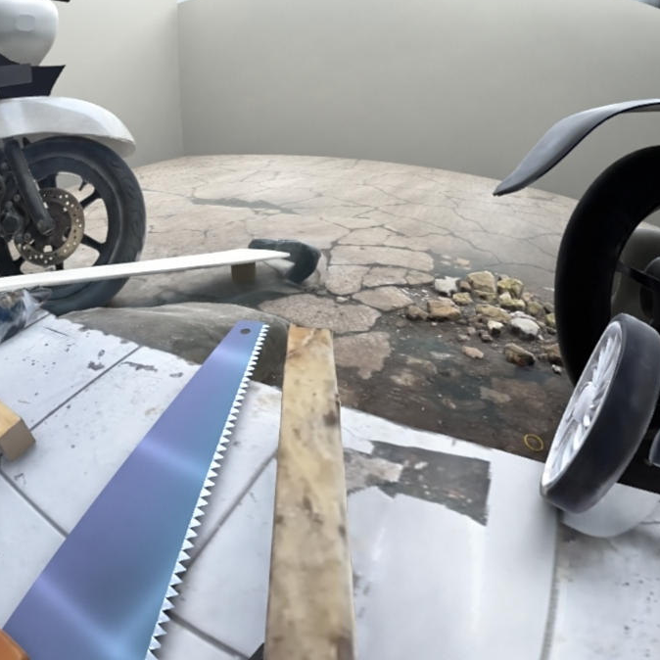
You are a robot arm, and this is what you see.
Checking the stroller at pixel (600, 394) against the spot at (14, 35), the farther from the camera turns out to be the spot at (14, 35).
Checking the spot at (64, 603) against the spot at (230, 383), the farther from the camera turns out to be the spot at (230, 383).
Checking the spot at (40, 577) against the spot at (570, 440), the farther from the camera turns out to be the spot at (570, 440).
